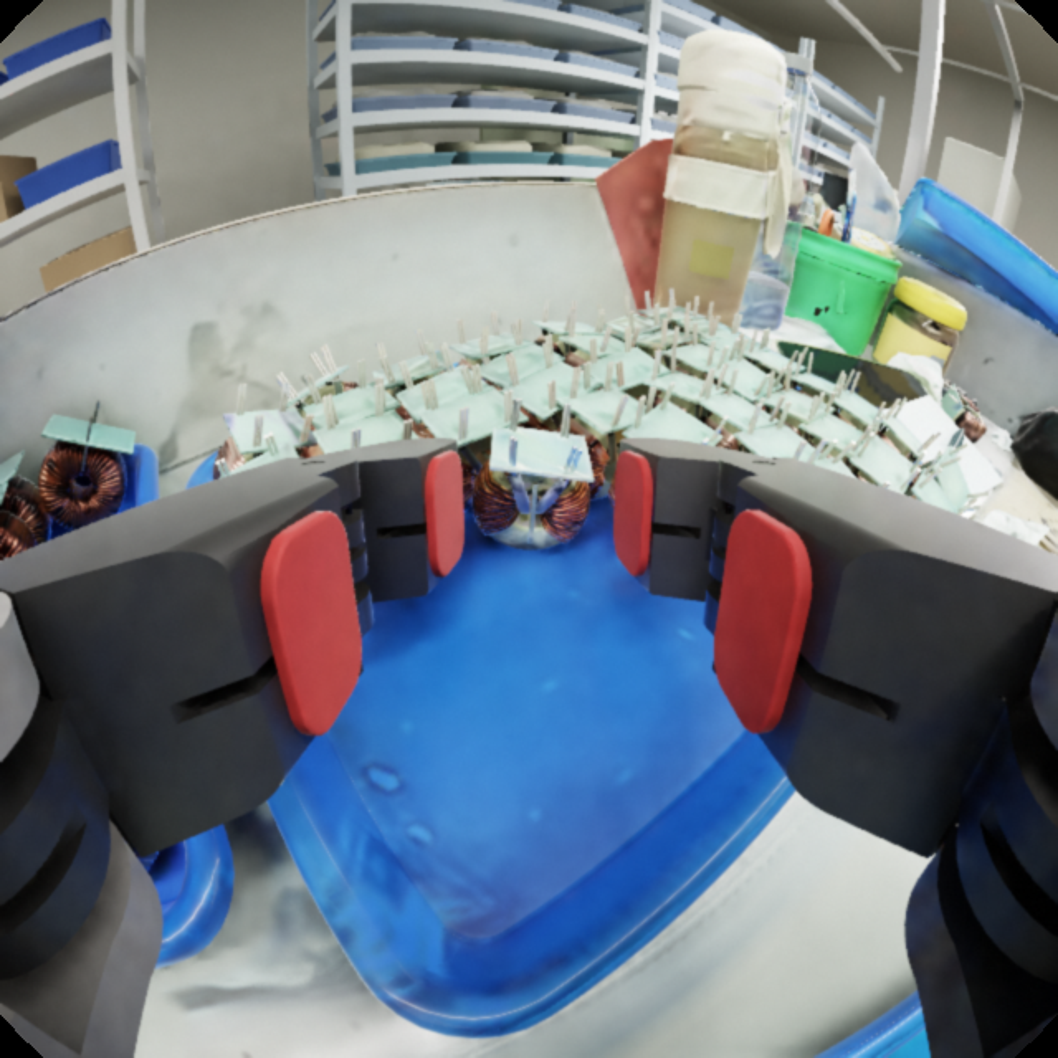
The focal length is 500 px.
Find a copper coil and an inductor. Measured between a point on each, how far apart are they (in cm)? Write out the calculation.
Copper coil: at (539, 478), depth ≈ 16.8 cm
Inductor: at (57, 480), depth ≈ 15.7 cm
Gap in the image plane ≈ 22.6 cm
Depth gap = 16.8 − 15.7 = 1.1 cm
Total distance = √(gap in the image plane² + depth gap²) = √(22.6² + 1.1²) = 22.6 cm
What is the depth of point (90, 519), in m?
0.177
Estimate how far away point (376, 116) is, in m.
1.157
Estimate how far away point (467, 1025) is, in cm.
6.2
